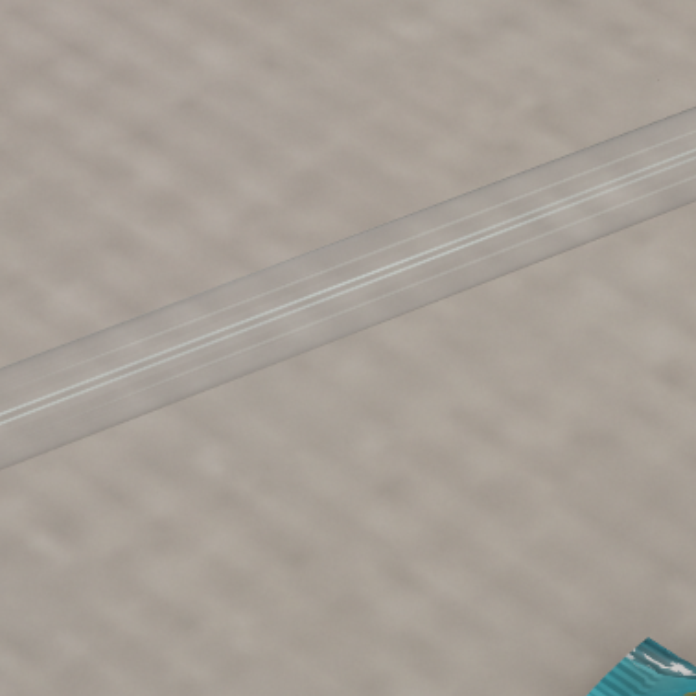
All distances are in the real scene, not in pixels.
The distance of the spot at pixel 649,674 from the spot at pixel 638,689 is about 0.3 cm.
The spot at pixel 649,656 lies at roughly 42.4 cm from the camera.
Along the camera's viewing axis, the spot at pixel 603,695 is 42.0 cm out.
